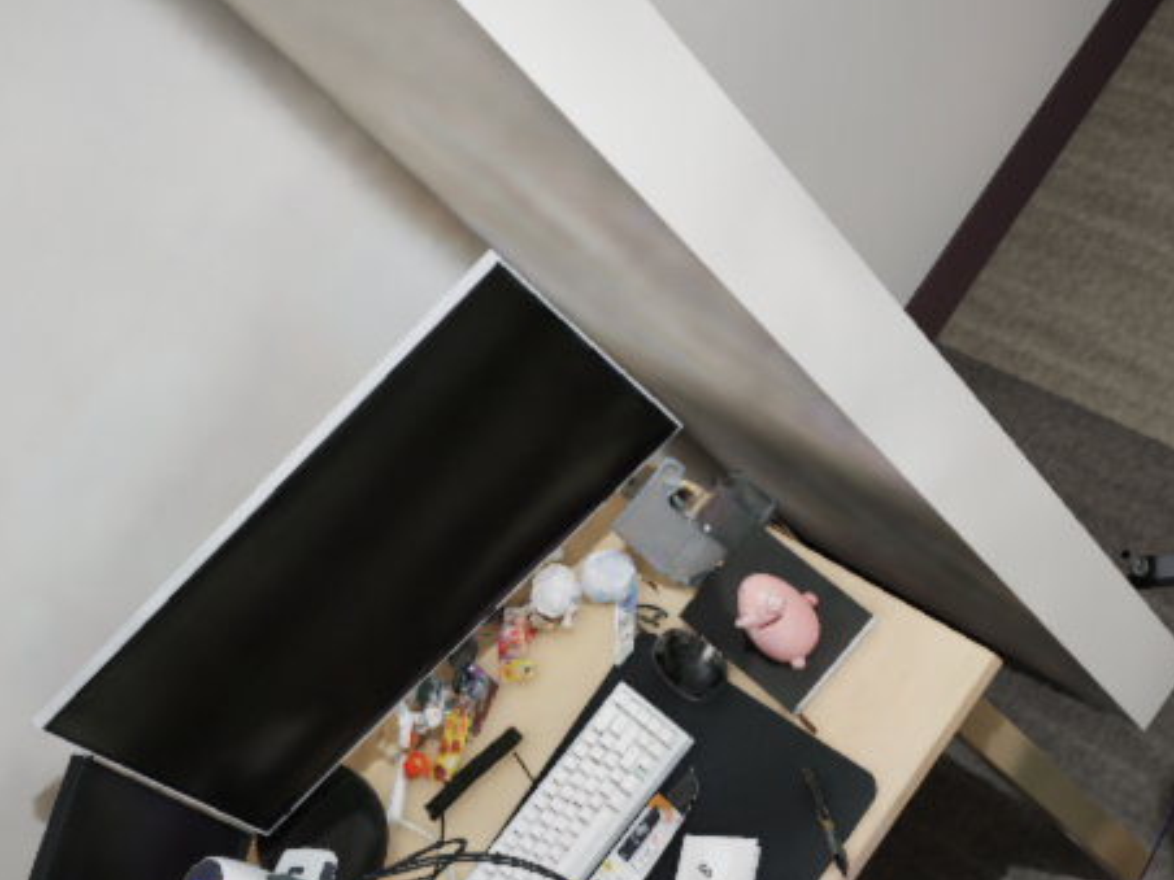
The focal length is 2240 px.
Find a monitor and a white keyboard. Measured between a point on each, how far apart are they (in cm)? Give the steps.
Monitor: pixel (333, 660), depth ≈ 258.4 cm
White keyboard: pixel (583, 777), depth ≈ 260.6 cm
Offset in the image plane ≈ 31.8 cm
Depth offset = 260.6 − 258.4 = 2.2 cm
Distance = √(offset in the image plane² + depth offset²) = √(31.8² + 2.2²) = 31.9 cm
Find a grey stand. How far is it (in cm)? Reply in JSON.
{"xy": [668, 507], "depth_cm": 261.5}
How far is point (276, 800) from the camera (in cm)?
270.3
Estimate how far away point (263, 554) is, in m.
2.412
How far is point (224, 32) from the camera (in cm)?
243.9
